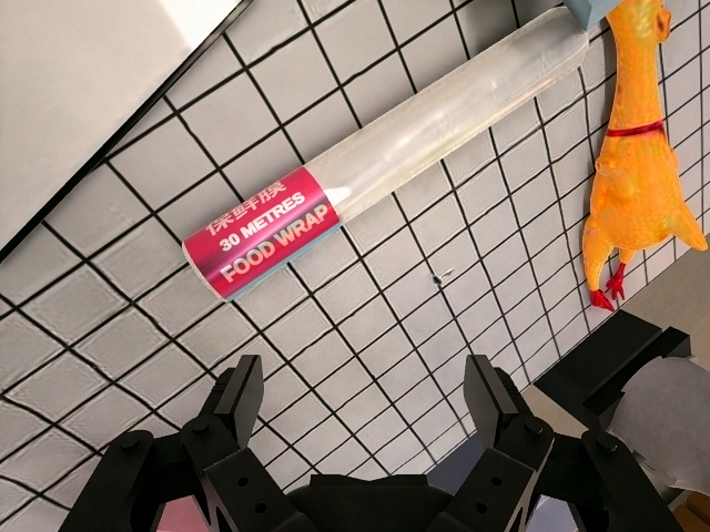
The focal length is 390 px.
What distance separates the orange rubber chicken at 626,212 from the plastic wrap roll at 422,123 (cm)? -> 23.3 cm
what depth is the plastic wrap roll at 422,123 at
[cm] -> 24.2 cm
What is the depth value of the orange rubber chicken at 626,212 (cm)? -> 35.0 cm
So how far away from us is pixel 364,294 in this picture (cm)? -> 32.4 cm
Depth order question: does pixel 311,10 come after pixel 688,182 going away from the camera? -> no
Which is closer to the camera if you compare pixel 279,345 and pixel 33,288? -> pixel 33,288
Measure pixel 279,345 to pixel 460,530, straight line. [cm] -> 24.4 cm
